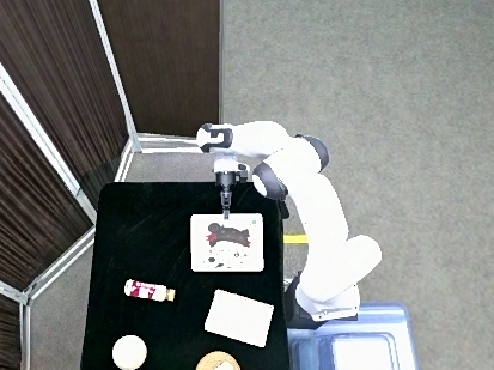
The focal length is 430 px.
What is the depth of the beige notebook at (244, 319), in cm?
153.4
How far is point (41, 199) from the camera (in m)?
1.796
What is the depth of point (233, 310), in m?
1.516
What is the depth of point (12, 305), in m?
2.084
